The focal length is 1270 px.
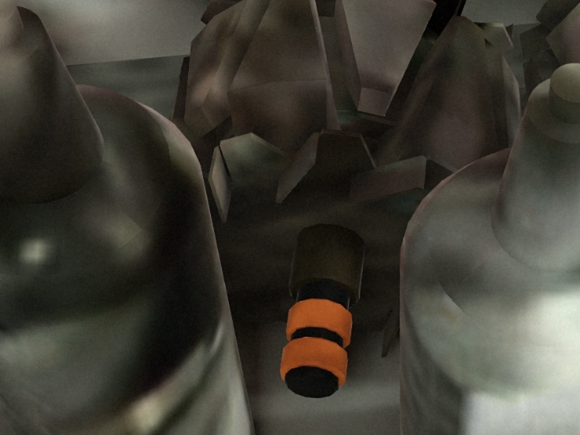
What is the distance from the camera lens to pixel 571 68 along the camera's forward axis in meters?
0.193

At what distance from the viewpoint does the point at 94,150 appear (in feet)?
0.727

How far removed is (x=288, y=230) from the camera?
30.3cm

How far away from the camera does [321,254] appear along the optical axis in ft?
0.965

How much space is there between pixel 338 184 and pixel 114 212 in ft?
0.249

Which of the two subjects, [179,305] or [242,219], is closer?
[179,305]

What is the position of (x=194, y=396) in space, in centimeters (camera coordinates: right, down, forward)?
(-2.0, 3.7, 26.3)

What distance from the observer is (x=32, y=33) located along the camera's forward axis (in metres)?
0.201

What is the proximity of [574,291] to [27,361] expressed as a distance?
99 millimetres

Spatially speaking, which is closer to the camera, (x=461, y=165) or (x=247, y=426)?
(x=461, y=165)

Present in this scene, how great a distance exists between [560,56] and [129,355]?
134 millimetres

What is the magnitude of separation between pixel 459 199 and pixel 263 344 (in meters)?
0.125

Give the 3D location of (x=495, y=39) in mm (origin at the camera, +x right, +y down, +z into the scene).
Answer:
(52, -45, 320)

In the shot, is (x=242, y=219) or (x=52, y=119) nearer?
(x=52, y=119)

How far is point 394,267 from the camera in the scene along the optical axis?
1.019ft

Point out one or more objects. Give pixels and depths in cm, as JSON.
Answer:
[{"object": "cylinder", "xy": [515, 331], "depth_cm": 21.4}]

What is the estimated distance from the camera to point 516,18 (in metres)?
0.391

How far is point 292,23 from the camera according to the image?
289 mm
